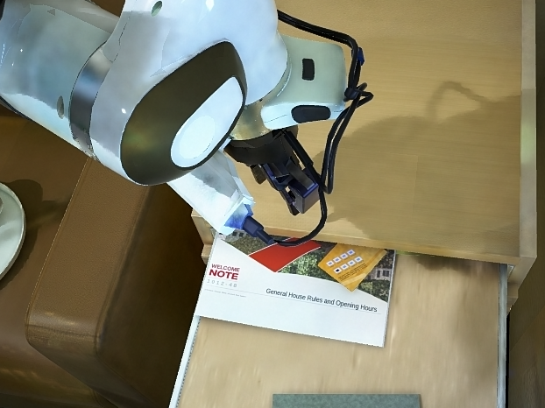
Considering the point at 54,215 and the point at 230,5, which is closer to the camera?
the point at 230,5

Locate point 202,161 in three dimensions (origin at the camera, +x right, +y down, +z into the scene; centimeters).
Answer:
(-4.8, -2.9, 43.6)

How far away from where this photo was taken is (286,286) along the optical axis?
28.62 inches

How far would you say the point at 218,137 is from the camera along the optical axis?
1.430 ft

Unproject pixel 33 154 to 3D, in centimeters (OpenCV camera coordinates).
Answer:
(-44.9, -9.3, 119.7)

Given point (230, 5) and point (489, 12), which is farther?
point (489, 12)

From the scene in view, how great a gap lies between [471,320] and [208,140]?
404mm

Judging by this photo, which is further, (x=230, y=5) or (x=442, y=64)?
(x=442, y=64)

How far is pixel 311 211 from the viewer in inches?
29.02

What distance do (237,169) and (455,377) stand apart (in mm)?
348

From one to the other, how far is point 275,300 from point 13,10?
42.1 cm

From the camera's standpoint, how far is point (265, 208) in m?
0.75

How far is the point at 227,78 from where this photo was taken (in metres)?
0.41

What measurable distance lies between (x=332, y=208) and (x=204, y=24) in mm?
375

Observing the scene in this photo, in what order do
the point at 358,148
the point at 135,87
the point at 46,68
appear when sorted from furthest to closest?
the point at 358,148
the point at 46,68
the point at 135,87

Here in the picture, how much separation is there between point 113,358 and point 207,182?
1.177 ft

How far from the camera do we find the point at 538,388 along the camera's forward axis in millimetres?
993

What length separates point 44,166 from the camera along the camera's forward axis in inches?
46.26

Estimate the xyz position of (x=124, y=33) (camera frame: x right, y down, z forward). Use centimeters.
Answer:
(-9.1, -10.5, 39.3)

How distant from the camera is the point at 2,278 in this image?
103.1 centimetres

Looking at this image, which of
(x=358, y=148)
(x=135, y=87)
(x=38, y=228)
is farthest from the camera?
(x=38, y=228)

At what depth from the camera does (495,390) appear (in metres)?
0.64

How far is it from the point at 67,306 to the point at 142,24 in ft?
1.50
